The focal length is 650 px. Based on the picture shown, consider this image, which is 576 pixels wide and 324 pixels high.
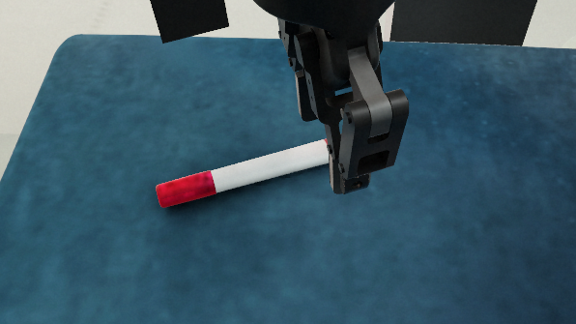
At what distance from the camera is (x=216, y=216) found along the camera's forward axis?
1.396ft

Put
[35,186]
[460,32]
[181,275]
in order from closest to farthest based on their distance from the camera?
[181,275] < [35,186] < [460,32]

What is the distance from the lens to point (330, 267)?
40.1 cm

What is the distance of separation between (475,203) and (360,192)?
0.248ft

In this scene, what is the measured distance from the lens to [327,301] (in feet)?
1.270

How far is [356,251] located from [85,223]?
0.176 metres

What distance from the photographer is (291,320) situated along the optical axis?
380mm

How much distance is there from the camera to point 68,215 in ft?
1.406

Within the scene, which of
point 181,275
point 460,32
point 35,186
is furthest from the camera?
point 460,32

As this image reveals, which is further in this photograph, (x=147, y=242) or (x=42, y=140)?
(x=42, y=140)

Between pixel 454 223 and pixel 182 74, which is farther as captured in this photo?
pixel 182 74

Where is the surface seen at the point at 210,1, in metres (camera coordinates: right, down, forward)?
(-0.027, -0.056, 0.225)

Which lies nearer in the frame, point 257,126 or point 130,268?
point 130,268

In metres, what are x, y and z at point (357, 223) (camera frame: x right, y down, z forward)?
(0.045, 0.040, 0.420)

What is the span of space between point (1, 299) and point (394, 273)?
0.238 metres

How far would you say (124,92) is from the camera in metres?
0.497

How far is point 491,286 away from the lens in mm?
390

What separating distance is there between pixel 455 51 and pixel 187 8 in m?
0.341

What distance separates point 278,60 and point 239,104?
0.185ft

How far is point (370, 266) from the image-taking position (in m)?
0.401

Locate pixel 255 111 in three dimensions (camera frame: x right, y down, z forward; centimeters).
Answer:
(-2.4, -3.8, 48.2)

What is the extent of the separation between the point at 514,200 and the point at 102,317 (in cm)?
27.0

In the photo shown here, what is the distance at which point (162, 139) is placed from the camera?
1.531 feet
